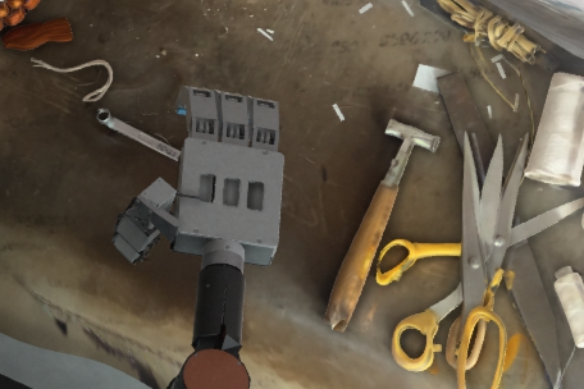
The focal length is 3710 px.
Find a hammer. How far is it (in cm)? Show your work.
Pixel: (365, 252)
Opposite edges: (337, 331), (415, 128)
Span in pixels = √((415 - 337)² + (331 - 128)²) = 217 px
Actual span ≈ 23.0 cm
Distance = focal length · actual span / span in pixels = 3710 · 23.0 / 217 = 393.2 cm
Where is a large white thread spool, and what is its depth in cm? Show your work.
Pixel: (564, 122)
Opposite edges: (550, 182), (574, 74)
Span in pixels = √((574 - 550)² + (182 - 74)²) = 111 px
Actual span ≈ 12.0 cm
Distance = focal length · actual span / span in pixels = 3710 · 12.0 / 111 = 401.1 cm
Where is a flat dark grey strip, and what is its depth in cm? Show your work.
Pixel: (535, 297)
Opposite edges: (510, 245), (558, 383)
Span in pixels = √((558 - 510)² + (383 - 245)²) = 146 px
Actual span ≈ 15.2 cm
Distance = focal length · actual span / span in pixels = 3710 · 15.2 / 146 = 386.2 cm
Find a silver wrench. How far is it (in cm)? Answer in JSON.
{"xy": [159, 145], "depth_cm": 388.9}
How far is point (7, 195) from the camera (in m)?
3.887
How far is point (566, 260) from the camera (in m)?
3.872
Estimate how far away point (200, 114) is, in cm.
370.6
